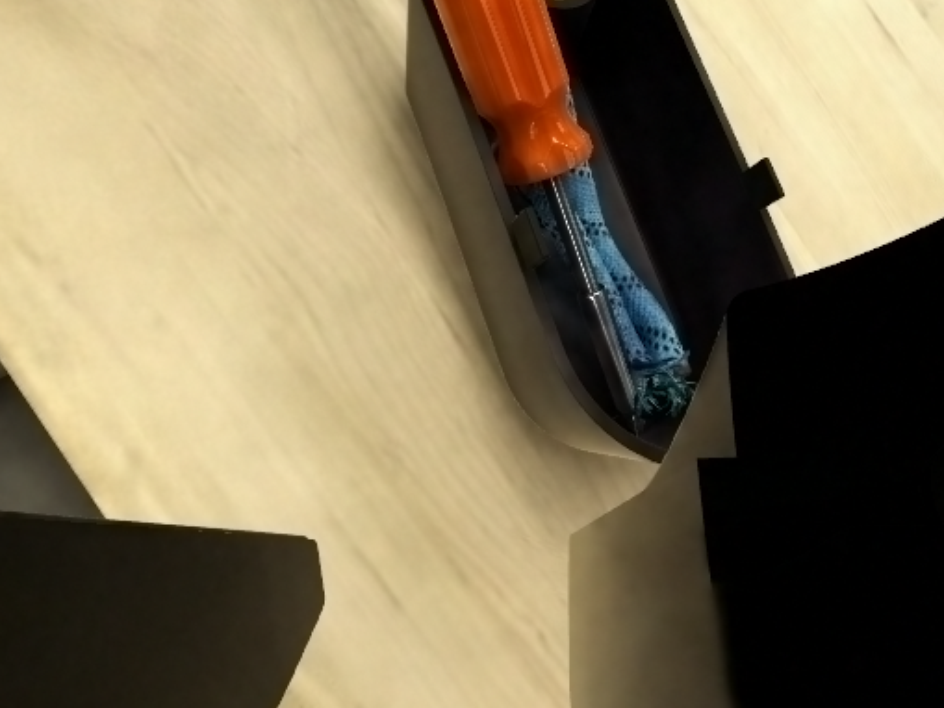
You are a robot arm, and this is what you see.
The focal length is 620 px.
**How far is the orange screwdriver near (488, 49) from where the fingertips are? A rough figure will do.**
About 13 cm.

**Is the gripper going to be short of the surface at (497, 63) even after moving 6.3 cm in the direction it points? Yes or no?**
Yes.

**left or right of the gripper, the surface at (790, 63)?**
Right.

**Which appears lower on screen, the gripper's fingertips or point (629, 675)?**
Point (629, 675).

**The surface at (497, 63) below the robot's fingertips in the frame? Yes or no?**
No.

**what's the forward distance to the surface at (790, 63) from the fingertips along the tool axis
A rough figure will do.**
About 28 cm.

